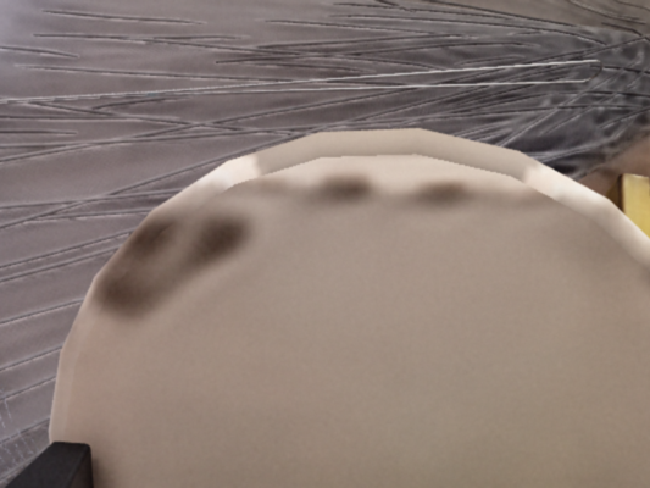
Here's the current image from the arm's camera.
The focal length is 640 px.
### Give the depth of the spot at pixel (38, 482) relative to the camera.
I'd estimate 7.9 cm.

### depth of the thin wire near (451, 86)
Roughly 23.9 cm from the viewpoint.

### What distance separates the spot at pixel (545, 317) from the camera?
Estimated at 7.7 cm.

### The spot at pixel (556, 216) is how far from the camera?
7.4 cm, roughly.

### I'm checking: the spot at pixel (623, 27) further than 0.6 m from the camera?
nope

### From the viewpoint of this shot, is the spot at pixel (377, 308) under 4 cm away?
nope

